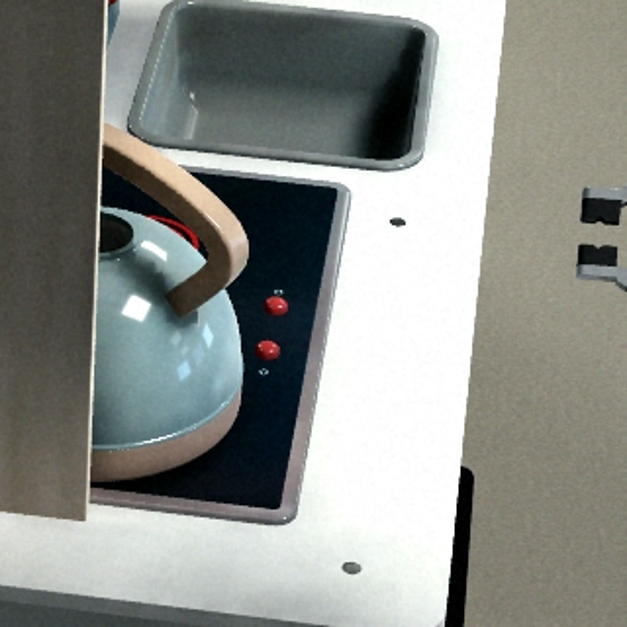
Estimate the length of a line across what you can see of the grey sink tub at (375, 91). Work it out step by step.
True size ~ 14.8 cm
Edge pixels: (143, 67), (430, 98)
Size in the image = sqrt((430 - 143)**2 + (98 - 67)**2) = 289 px
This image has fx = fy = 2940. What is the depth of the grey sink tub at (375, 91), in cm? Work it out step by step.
Depth = focal length * true size / size in the image = 2940 * 14.8 / 289 = 150.6 cm
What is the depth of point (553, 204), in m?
2.984
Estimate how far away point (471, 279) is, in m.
1.362
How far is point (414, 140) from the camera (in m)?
1.463
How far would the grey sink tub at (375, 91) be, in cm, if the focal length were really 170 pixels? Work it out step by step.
Depth = focal length * true size / size in the image = 170 * 14.8 / 289 = 8.7 cm
